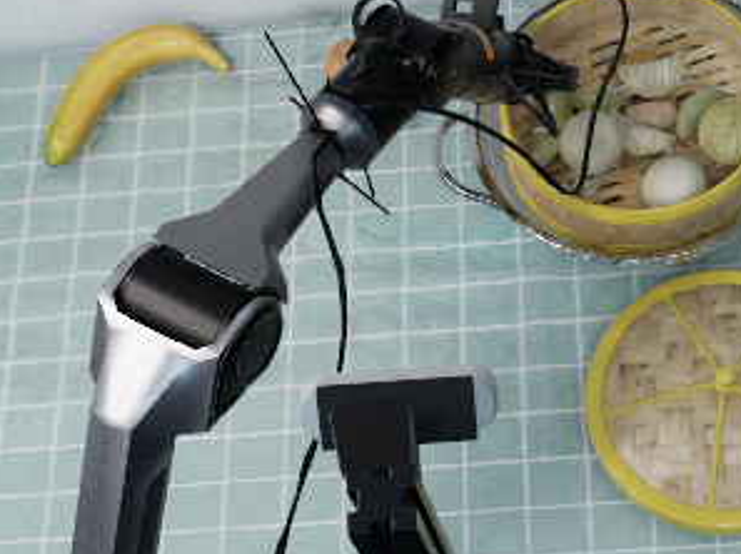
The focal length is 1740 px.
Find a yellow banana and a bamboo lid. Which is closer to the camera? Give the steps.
Yellow banana: at (130, 61), depth ~ 153.6 cm
Bamboo lid: at (709, 388), depth ~ 133.5 cm
Compare the depths: 133.5 < 153.6
Answer: bamboo lid
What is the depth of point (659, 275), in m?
1.428
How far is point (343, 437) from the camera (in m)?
0.760
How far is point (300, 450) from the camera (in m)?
1.388
